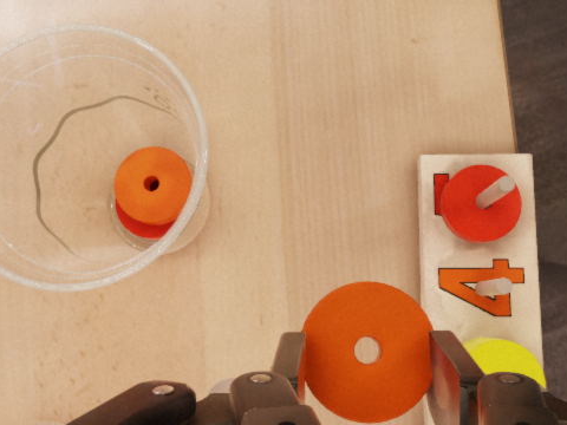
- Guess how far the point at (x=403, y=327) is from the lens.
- 0.165m
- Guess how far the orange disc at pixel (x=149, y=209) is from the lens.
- 0.298m
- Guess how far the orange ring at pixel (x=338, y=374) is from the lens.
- 0.163m
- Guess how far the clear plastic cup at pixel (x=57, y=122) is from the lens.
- 0.266m
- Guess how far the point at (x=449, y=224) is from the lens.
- 0.291m
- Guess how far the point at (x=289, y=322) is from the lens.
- 0.310m
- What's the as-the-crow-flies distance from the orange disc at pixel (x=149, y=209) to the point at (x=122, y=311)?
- 0.057m
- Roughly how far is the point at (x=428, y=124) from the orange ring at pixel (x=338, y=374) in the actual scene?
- 0.189m
